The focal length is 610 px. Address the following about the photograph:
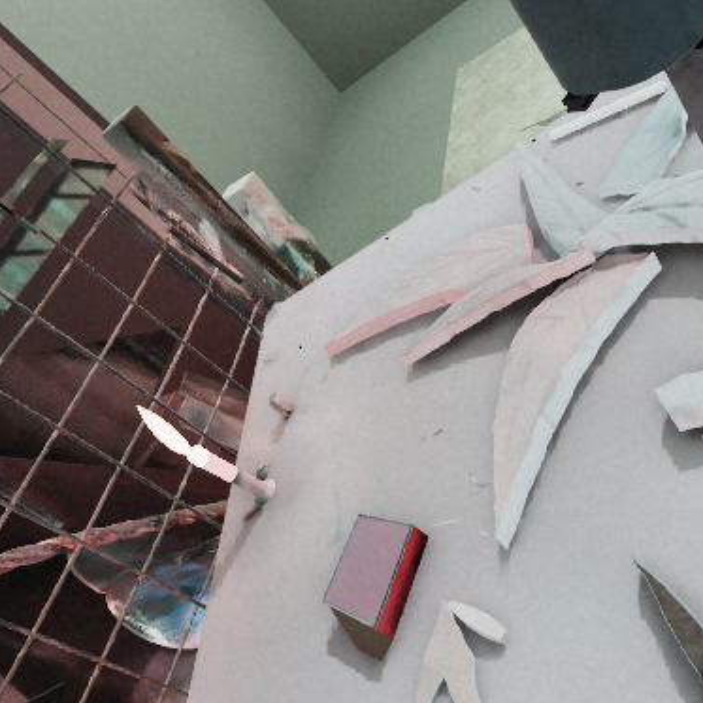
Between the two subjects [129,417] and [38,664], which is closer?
[129,417]

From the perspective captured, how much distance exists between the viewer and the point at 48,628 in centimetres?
73.5

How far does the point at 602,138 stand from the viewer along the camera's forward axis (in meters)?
0.418

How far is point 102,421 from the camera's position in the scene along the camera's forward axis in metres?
0.636

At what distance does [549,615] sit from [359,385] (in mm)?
210

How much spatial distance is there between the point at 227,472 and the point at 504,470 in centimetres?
19.1

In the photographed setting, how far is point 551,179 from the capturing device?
40.3 cm

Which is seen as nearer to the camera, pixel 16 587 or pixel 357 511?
pixel 357 511

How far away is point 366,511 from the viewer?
0.355m

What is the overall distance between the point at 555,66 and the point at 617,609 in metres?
0.196

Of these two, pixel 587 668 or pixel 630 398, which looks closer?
pixel 587 668

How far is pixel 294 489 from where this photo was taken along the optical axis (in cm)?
41.0

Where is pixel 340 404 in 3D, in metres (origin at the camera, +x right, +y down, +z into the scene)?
(-0.009, 0.037, 0.434)

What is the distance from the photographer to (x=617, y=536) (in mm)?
255

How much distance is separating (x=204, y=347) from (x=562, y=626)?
2.868ft

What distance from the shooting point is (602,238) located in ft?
1.090

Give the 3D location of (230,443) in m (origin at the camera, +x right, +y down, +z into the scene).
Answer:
(-0.147, 0.110, 0.735)
